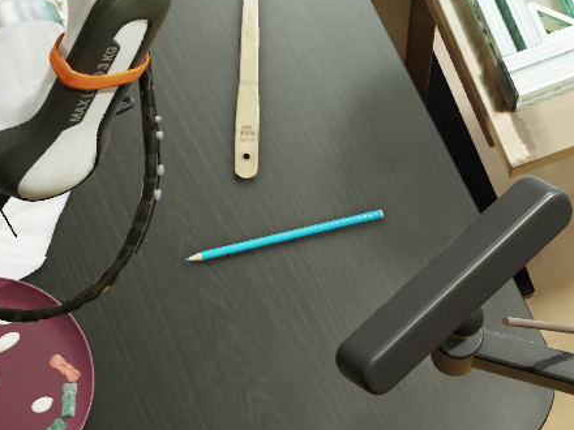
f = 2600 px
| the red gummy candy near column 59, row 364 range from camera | 220 centimetres. |
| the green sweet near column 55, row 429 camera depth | 219 centimetres. |
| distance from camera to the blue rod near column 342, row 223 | 225 centimetres. |
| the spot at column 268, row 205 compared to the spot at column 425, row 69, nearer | The spot at column 268, row 205. |
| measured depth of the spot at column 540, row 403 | 220 centimetres. |
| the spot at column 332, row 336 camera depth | 222 centimetres. |
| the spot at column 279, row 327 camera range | 222 centimetres. |
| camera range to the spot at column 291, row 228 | 225 centimetres. |
